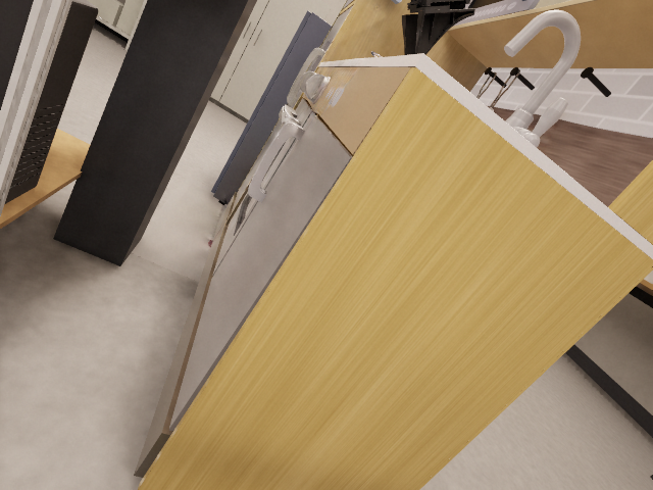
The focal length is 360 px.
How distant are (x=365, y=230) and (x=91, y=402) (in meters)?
0.499

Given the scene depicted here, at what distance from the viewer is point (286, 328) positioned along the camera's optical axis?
0.398 metres

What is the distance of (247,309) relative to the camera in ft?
1.318

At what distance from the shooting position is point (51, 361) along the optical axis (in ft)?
1.837

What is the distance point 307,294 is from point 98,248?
2.080 ft

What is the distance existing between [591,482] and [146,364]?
1.533 meters

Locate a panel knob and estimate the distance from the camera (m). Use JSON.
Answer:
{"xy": [313, 86], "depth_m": 0.676}

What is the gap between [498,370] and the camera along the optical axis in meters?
0.473

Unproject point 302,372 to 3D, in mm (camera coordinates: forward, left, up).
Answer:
(429, 28, -150)

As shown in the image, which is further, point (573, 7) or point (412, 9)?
point (412, 9)

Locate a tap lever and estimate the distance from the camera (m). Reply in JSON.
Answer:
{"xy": [559, 104], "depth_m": 0.482}

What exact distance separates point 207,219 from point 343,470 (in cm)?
95.9

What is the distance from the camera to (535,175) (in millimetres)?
357

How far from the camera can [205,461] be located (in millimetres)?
474

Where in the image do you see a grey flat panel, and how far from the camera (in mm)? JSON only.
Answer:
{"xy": [313, 148], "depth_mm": 502}

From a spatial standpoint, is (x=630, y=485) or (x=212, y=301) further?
(x=630, y=485)

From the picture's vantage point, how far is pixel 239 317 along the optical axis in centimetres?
41.6

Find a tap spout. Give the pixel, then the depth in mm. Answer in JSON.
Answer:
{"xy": [572, 39], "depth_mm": 498}

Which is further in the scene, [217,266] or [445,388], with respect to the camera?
[217,266]

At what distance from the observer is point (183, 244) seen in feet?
3.440

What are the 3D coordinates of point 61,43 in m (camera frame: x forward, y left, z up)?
(0.458, 0.334, 0.254)

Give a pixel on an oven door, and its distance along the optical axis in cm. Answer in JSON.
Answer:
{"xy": [248, 204], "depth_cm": 100.7}
